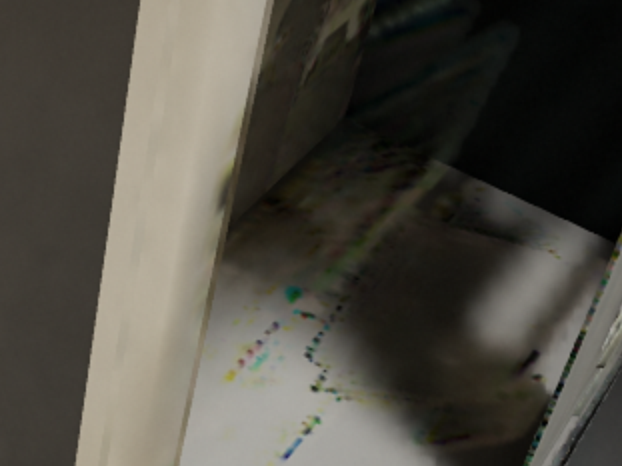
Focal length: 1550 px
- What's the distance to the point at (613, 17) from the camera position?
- 0.426 metres
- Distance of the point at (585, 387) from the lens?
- 0.387 metres
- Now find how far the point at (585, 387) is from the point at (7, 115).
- 0.337 metres
